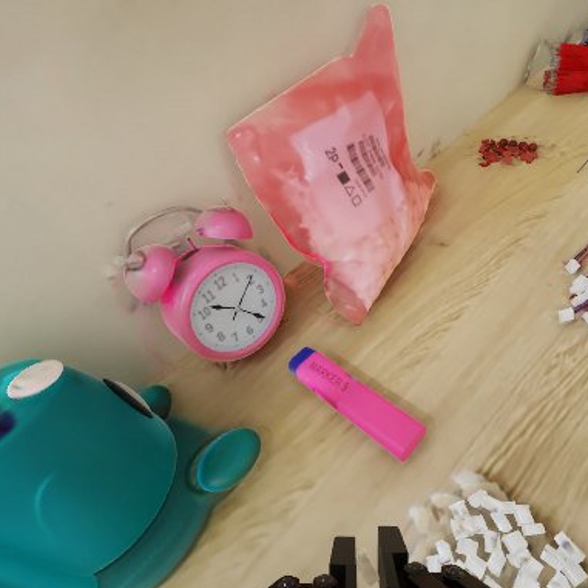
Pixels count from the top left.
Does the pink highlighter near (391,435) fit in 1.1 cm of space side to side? No
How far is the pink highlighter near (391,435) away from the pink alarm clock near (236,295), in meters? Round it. 0.15 m
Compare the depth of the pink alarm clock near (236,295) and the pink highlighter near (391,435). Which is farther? The pink alarm clock
